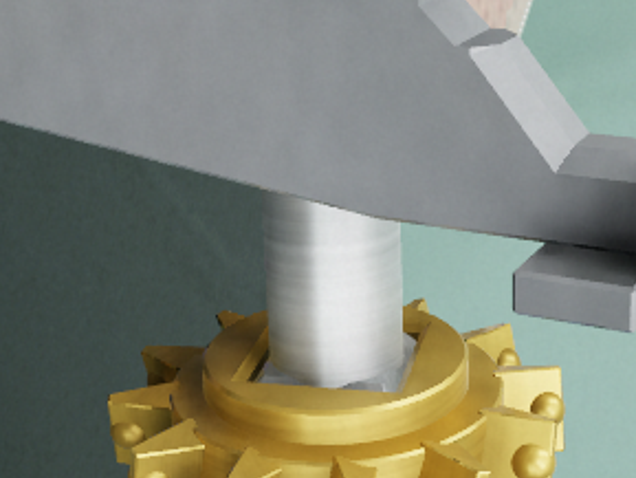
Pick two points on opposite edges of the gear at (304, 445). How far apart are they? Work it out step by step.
Physical span ≈ 4.4 cm
Edges: (117, 458), (563, 428)
Span in pixels = √((563 - 117)² + (458 - 428)²) = 447 px
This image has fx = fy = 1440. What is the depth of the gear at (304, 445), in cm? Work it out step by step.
Depth = focal length · physical span / span in pixels = 1440 · 4.4 / 447 = 14.2 cm
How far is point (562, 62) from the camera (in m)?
0.895
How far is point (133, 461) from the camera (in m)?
0.140
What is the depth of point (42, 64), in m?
0.111
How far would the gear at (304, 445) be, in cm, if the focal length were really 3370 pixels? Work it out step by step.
Depth = focal length · physical span / span in pixels = 3370 · 4.4 / 447 = 33.2 cm
